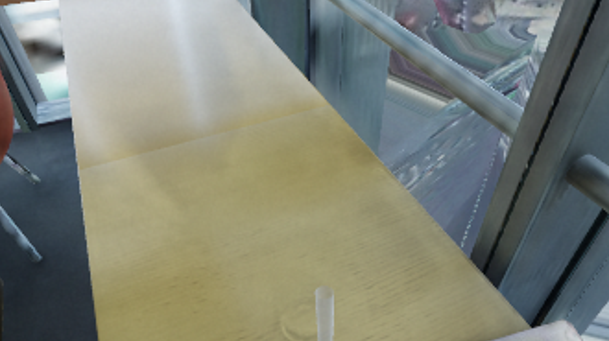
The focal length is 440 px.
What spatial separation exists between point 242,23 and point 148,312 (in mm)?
844

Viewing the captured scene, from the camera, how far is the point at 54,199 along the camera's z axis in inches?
68.69

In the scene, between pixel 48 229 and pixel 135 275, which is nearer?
pixel 135 275

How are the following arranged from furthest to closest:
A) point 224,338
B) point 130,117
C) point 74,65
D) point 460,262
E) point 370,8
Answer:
1. point 74,65
2. point 130,117
3. point 370,8
4. point 460,262
5. point 224,338

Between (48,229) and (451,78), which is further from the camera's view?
(48,229)

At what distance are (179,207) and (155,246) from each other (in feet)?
0.246

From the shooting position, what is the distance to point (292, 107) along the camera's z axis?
2.863ft

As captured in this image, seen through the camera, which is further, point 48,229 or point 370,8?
point 48,229

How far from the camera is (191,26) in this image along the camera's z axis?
3.797 feet

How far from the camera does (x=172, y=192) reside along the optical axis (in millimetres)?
700

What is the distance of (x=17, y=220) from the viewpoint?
167.1 centimetres

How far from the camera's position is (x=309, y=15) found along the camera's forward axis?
138.0 centimetres

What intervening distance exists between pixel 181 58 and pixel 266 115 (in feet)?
1.025

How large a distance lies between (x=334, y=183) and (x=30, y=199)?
150.5 centimetres

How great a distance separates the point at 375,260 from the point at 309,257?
0.090 metres

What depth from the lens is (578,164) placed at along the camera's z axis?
465mm

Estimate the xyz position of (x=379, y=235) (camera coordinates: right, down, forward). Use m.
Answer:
(0.108, 0.092, 0.625)

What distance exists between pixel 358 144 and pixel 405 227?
20.2cm

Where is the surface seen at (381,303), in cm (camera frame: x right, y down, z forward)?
(9.6, 16.5, 54.3)

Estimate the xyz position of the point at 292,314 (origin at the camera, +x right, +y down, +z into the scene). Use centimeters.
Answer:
(-1.3, 17.4, 53.6)

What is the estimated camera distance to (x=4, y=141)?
4.368 feet

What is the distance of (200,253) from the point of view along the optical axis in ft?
2.000

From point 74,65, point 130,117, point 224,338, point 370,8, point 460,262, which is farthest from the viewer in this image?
point 74,65
